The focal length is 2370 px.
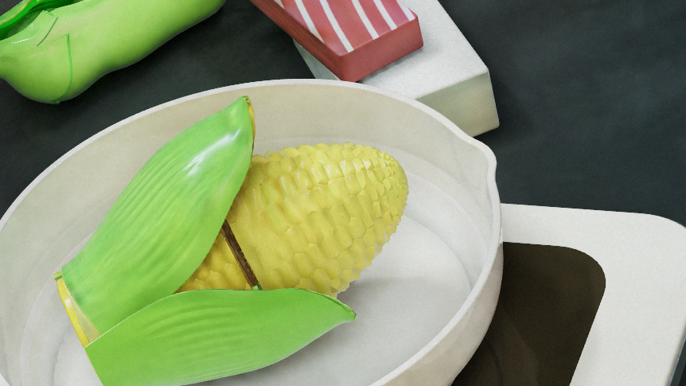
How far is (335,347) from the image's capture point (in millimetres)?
527

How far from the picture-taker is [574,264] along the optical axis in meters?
0.536

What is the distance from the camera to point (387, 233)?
51.6 centimetres

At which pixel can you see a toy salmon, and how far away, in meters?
[357,22], 0.632 meters

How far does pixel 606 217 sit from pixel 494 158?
4.0cm

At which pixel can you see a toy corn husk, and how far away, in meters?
(173, 180), 0.500 meters

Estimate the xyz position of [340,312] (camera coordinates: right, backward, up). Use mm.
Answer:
(-1, -506, -25)

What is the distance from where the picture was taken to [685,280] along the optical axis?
52.5 cm

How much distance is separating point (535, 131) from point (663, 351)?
0.439 ft

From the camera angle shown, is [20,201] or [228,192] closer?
[228,192]

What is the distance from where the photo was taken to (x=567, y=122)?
2.075ft

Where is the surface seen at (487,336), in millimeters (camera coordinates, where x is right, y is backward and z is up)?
(32, -524, -32)

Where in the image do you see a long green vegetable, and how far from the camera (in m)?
(114,26), 0.676 m

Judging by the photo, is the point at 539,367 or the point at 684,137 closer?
the point at 539,367

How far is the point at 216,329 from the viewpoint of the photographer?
500 mm

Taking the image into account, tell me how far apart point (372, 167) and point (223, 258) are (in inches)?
1.51

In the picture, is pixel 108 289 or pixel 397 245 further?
pixel 397 245

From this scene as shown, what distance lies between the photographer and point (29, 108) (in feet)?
2.257

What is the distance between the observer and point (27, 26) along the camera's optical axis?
666 millimetres

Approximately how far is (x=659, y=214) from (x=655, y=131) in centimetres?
3.3
